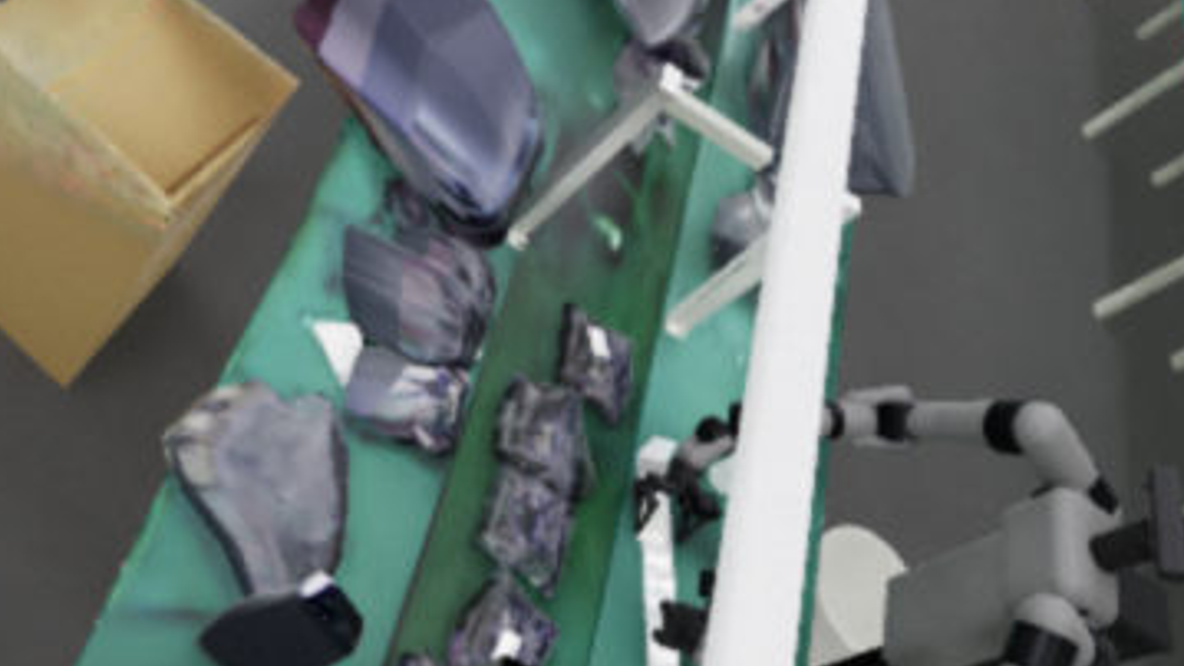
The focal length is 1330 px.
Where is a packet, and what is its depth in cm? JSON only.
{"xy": [529, 407], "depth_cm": 223.6}
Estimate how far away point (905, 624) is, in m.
2.20
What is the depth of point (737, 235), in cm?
271.2
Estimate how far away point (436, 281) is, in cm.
218.4
